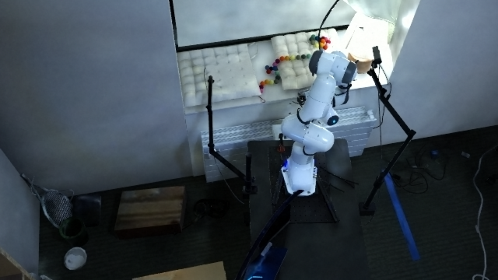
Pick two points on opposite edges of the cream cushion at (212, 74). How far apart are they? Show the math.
Physical span ≈ 42.9 cm
Edges: (181, 79), (253, 69)
Span in pixels = √((253 - 181)² + (79 - 69)²) = 73 px
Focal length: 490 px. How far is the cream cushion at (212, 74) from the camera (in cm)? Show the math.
Depth = focal length · physical span / span in pixels = 490 · 42.9 / 73 = 288.0 cm
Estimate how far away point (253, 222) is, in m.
2.42
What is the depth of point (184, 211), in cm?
324.6
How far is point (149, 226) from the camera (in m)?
3.02
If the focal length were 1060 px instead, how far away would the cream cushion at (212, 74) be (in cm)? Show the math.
Depth = focal length · physical span / span in pixels = 1060 · 42.9 / 73 = 622.9 cm
